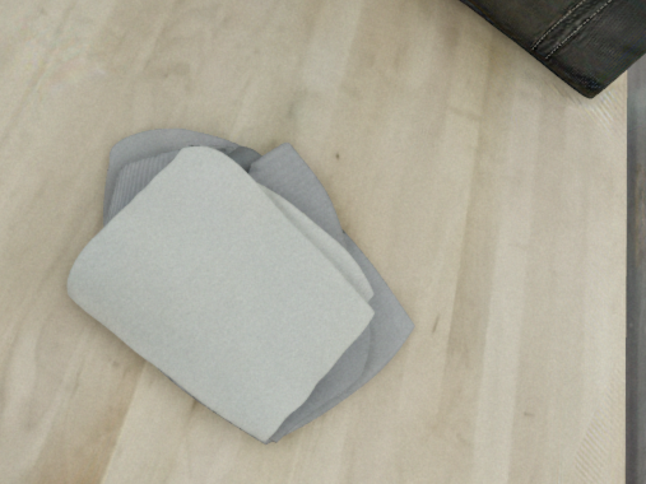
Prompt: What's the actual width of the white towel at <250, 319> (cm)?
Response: 18.7 cm.

